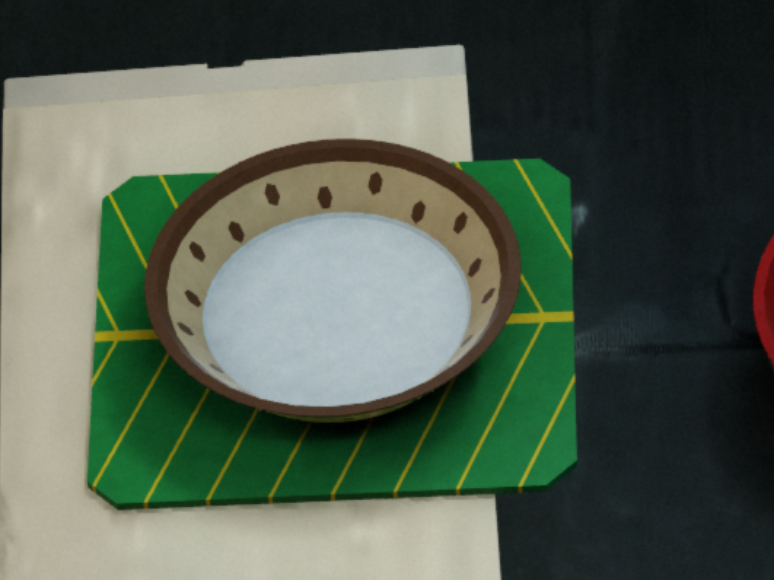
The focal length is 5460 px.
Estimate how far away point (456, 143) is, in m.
1.483
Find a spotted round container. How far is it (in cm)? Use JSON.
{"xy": [309, 303], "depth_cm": 142.7}
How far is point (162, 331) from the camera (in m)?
1.402
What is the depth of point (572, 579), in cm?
154.6
